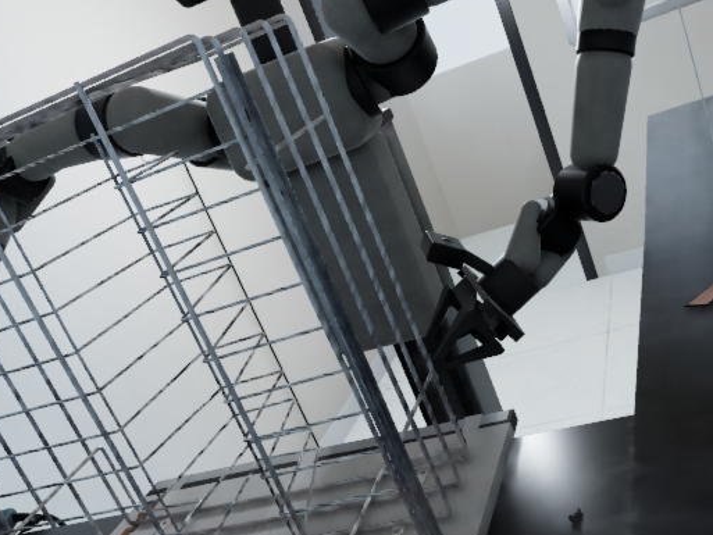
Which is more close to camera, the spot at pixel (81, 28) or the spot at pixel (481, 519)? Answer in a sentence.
The nearer one is the spot at pixel (481, 519).

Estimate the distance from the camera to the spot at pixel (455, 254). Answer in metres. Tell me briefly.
Estimated at 0.865 m.

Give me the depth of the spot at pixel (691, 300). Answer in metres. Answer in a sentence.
It's roughly 1.072 m from the lens.

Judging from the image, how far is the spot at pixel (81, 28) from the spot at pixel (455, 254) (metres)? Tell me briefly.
Roughly 1.941 m.

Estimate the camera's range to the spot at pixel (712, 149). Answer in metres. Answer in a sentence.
It's roughly 1.722 m from the lens.

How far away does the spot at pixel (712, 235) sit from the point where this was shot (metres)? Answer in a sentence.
I'd estimate 1.268 m.

